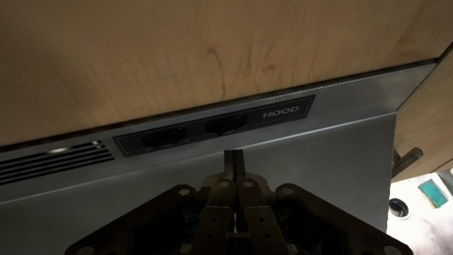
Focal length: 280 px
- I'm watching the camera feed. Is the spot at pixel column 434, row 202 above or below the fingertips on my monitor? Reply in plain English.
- The spot at pixel column 434, row 202 appears below the fingertips in the photo.
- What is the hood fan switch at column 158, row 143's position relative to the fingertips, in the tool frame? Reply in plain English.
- Getting the fingertips onto the hood fan switch at column 158, row 143 requires moving 5.2 cm left, 0.6 cm up and 1.6 cm forward.
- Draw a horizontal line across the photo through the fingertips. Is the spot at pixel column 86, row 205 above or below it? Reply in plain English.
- In the photo, the spot at pixel column 86, row 205 is below the fingertips.
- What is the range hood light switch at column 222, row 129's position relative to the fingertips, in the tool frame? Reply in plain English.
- Getting the fingertips onto the range hood light switch at column 222, row 129 requires moving 0.7 cm left, 1.3 cm up and 2.4 cm forward.
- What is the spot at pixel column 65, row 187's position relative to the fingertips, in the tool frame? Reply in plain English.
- Getting the fingertips onto the spot at pixel column 65, row 187 requires moving 13.3 cm left, 3.8 cm down and 2.7 cm forward.
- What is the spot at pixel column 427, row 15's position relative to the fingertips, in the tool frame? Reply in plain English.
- Getting the fingertips onto the spot at pixel column 427, row 15 requires moving 11.6 cm right, 8.9 cm up and 2.0 cm forward.
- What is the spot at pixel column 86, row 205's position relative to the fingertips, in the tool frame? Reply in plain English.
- Getting the fingertips onto the spot at pixel column 86, row 205 requires moving 11.6 cm left, 5.2 cm down and 2.1 cm forward.
